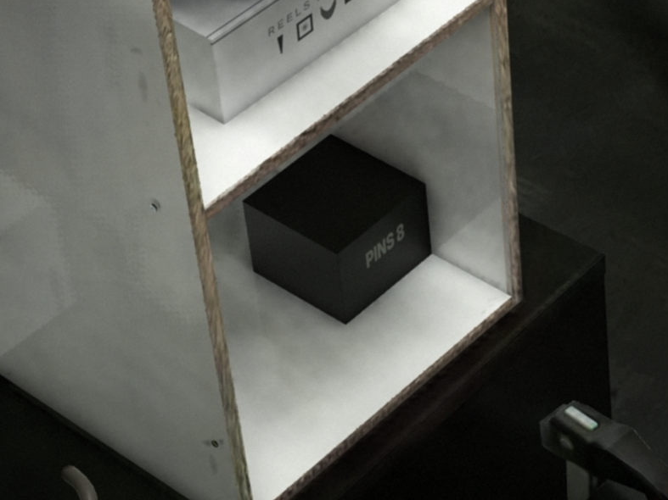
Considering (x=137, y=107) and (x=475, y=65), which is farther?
(x=475, y=65)

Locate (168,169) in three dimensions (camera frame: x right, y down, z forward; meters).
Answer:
(-0.104, -0.051, 1.520)

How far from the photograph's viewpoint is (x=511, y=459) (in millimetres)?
1952

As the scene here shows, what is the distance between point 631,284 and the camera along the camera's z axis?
2.600 metres

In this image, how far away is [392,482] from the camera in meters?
1.819

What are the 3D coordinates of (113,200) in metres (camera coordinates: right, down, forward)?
(-0.145, -0.033, 1.596)

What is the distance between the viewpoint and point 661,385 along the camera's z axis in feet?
8.161

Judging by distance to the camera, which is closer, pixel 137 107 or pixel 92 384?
pixel 137 107

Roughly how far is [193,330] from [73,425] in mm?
259

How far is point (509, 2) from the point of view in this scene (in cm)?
298.5

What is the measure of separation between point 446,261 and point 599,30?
1069mm

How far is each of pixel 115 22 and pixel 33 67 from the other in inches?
4.89

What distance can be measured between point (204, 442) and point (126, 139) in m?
0.269

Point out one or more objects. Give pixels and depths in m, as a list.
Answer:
- black box (286, 271): 1.897 m
- white shelf (89, 210): 1.628 m

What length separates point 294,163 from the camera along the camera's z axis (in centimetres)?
191.1

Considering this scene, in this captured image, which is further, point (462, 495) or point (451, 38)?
point (462, 495)

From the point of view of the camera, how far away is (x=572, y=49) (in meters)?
2.905

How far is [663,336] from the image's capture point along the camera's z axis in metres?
2.539
